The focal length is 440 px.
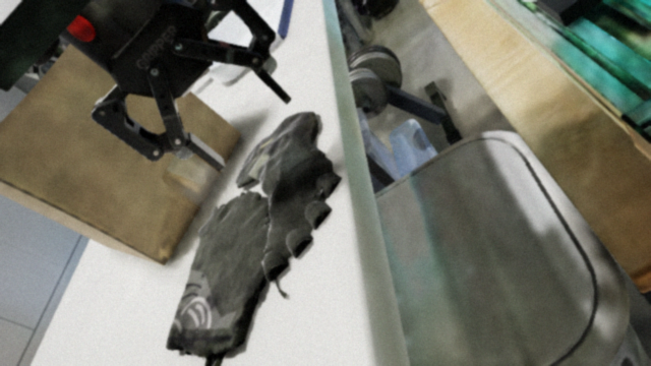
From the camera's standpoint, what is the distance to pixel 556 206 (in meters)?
0.503

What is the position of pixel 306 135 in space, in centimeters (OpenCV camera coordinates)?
(-1.8, -4.6, 42.4)

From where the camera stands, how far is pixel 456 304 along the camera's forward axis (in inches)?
20.21

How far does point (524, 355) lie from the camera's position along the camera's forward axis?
433mm

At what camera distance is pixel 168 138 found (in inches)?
13.76

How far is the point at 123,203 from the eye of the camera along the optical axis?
479 millimetres

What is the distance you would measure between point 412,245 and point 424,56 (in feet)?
5.494

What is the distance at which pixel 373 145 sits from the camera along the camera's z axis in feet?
4.465

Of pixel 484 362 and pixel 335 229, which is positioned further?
pixel 484 362

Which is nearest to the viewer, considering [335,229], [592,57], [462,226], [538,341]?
[335,229]

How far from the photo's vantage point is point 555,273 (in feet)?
1.491

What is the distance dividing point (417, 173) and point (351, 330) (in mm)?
459

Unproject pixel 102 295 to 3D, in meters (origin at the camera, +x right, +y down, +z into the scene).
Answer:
(-0.308, 0.155, 0.605)

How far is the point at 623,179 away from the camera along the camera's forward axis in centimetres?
34.7

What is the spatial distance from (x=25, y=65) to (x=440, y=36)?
210.0 cm

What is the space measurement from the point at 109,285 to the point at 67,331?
0.307 ft

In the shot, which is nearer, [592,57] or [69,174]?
[592,57]
